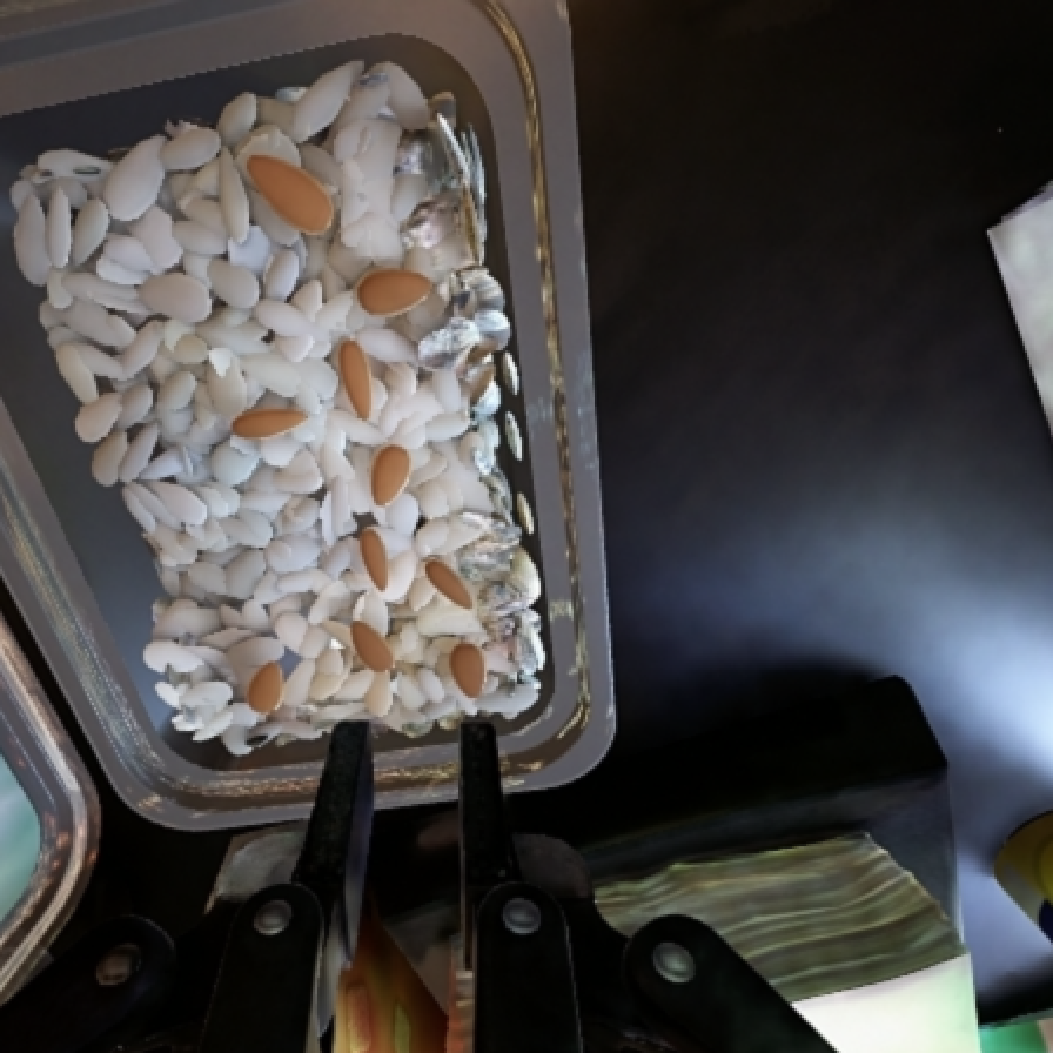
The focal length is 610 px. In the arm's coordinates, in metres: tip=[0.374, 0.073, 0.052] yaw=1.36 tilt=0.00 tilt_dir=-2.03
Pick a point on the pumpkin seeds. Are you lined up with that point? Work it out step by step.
Pumpkin seeds: pixel (135, 292)
Spot straight below the gripper: (424, 636)
Offset right in the picture ≈ -0.065 m
Offset up in the picture ≈ 0.086 m
Picture right, in the arm's axes = (cos(yaw), sin(yaw)) = (cos(1.36), sin(1.36)) = (0.209, 0.978)
Picture up, in the arm's axes = (-sin(yaw), cos(yaw)) = (-0.978, 0.209)
Move = offset right · picture right + offset up · picture up = -0.065 · (0.209, 0.978) + 0.086 · (-0.978, 0.209) = (-0.098, -0.046) m
Target = tip + move = (0.374, 0.073) + (-0.098, -0.046) = (0.276, 0.027) m
Distance to move = √((-0.098)² + (-0.046)²) = 0.108 m
Lined up (within 0.02 m)? 0.108 ≥ 0.02, so no
